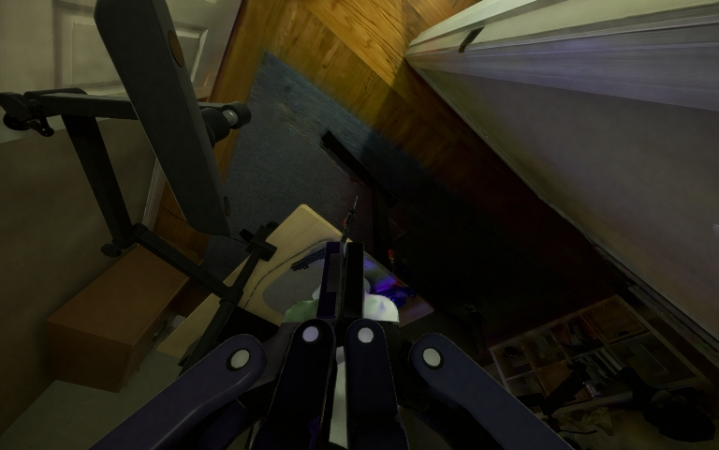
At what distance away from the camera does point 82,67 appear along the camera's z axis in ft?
2.06

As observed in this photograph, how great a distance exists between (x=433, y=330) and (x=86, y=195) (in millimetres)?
2244

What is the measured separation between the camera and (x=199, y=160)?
0.18 m

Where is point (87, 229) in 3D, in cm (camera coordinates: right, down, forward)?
(-147.6, 2.3, 122.7)

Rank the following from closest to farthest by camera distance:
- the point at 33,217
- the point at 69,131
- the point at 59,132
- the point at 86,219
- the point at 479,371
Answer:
the point at 479,371 < the point at 69,131 < the point at 59,132 < the point at 33,217 < the point at 86,219

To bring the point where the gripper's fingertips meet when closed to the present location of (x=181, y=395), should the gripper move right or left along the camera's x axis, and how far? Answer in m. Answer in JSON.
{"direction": "left", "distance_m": 0.036}

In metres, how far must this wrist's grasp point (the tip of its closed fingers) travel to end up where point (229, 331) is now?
0.96

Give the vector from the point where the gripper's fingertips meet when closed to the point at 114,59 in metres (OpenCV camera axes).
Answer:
(-0.140, -0.115, 0.026)

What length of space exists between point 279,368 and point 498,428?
0.177 feet

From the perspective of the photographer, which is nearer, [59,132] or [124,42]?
[124,42]

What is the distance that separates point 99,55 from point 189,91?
88.4 centimetres

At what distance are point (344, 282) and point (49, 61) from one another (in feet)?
3.23

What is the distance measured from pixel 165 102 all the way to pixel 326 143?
1306mm

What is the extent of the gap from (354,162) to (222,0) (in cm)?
91.7

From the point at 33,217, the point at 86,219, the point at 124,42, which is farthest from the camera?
the point at 86,219

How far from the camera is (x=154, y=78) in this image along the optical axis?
143mm

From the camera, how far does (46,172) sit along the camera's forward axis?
0.85m

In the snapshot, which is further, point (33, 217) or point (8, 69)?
point (33, 217)

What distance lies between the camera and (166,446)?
0.156 ft

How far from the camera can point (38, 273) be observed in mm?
1094

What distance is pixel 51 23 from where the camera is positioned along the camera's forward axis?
519 millimetres

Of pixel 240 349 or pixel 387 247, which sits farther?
pixel 387 247

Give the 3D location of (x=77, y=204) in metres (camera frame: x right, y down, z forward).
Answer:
(-1.336, -0.095, 1.070)

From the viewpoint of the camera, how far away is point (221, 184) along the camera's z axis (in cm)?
21.2

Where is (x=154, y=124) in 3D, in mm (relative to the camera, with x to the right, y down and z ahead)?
(-142, -70, 156)

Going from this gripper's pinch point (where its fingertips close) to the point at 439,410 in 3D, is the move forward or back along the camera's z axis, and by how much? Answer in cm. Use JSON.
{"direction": "back", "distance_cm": 4.0}

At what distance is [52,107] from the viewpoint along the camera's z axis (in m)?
0.26
